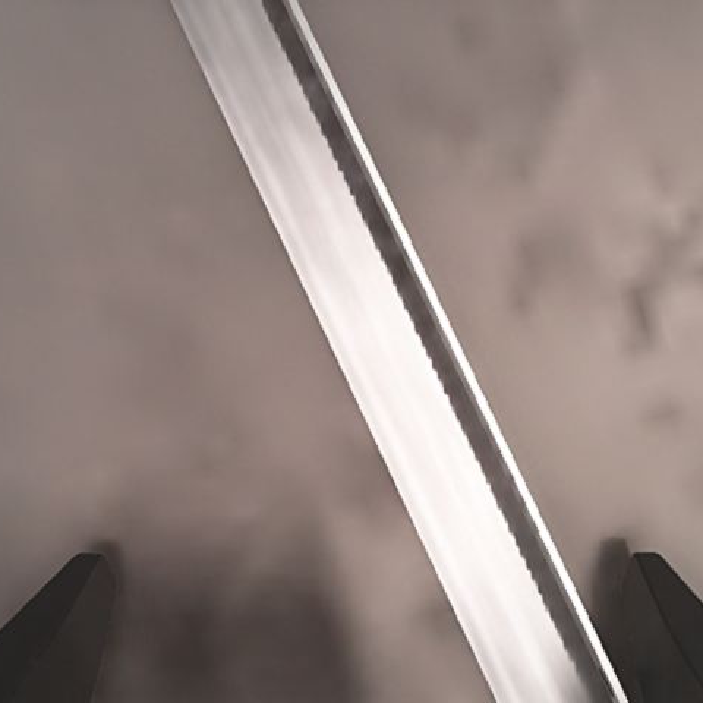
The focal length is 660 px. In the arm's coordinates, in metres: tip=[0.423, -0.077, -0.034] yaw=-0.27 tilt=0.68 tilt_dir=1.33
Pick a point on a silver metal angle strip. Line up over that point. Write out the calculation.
Silver metal angle strip: at (264, 104)
Going straight down, the gripper lands at: (371, 559)
Error right in the picture ≈ -0.018 m
Error up in the picture ≈ 0.081 m
Picture right, in the arm's axes = (cos(yaw), sin(yaw)) = (cos(-0.27), sin(-0.27)) = (0.964, -0.267)
Picture up, in the arm's axes = (-sin(yaw), cos(yaw)) = (0.267, 0.964)
Move = error right · picture right + error up · picture up = -0.018 · (0.964, -0.267) + 0.081 · (0.267, 0.964) = (0.004, 0.083) m
Goal = tip + move = (0.423, -0.077) + (0.004, 0.083) = (0.427, 0.006) m
Length of the move = √(0.004² + 0.083²) = 0.083 m
Lined up before moving (within 0.02 m)? 0.083 ≥ 0.02, so no
